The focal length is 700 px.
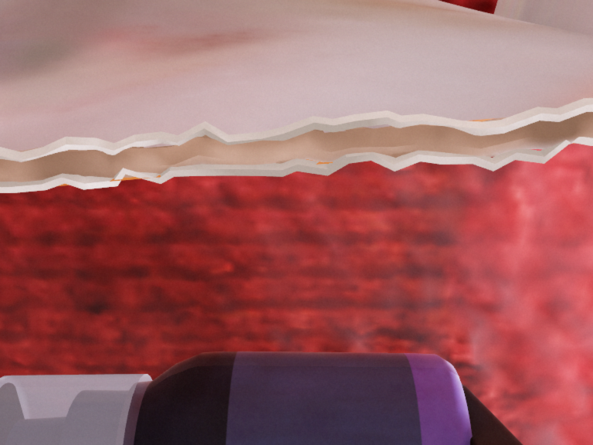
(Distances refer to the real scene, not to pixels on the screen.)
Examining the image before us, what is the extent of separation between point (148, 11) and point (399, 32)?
23mm

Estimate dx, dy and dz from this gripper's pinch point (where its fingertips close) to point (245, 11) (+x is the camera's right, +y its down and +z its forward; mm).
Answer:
(4, -47, -29)

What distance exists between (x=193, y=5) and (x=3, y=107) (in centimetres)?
2.5

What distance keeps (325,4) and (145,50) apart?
0.077ft

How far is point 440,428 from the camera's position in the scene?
76mm

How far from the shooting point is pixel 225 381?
3.18 inches

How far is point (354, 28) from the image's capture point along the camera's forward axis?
0.064 meters

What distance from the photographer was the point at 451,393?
8.0 centimetres

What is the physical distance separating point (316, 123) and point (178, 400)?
4.8 cm

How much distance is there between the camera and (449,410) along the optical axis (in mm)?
78

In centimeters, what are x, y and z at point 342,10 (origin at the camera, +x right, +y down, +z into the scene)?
(0.5, -2.1, 7.1)

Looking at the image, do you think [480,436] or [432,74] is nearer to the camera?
[432,74]

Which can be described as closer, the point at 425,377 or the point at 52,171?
the point at 52,171

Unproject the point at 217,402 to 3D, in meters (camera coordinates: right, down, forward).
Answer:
(-0.009, 0.020, 0.078)

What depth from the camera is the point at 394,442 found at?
7.6cm

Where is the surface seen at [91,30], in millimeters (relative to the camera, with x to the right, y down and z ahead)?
(-18, -17, 61)

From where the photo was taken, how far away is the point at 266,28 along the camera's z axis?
0.205 ft

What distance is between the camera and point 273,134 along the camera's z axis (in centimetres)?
4.2

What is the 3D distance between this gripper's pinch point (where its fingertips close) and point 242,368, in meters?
0.017

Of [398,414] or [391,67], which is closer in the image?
[391,67]

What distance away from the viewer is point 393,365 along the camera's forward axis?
84 millimetres

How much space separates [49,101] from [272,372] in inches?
1.75
